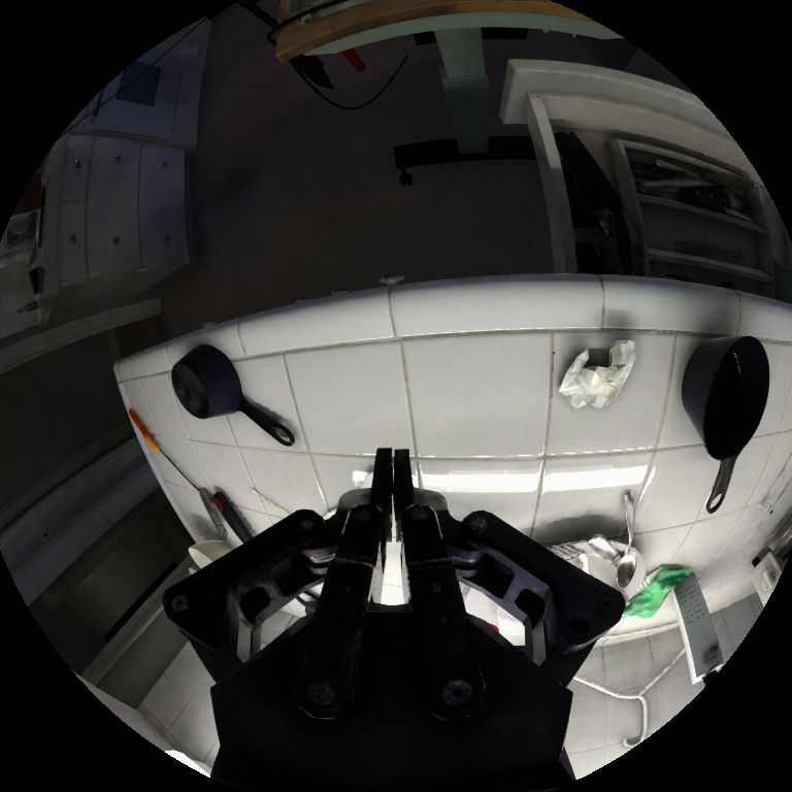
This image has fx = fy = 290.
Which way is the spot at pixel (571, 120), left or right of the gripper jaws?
Right, no doubt.
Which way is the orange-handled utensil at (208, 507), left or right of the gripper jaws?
Left, no doubt.
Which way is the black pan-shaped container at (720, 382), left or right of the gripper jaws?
Right, no doubt.
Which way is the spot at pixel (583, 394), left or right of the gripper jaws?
Right, no doubt.
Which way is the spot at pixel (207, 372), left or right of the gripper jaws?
Left, no doubt.
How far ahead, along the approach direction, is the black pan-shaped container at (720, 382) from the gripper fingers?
Roughly 16 millimeters.
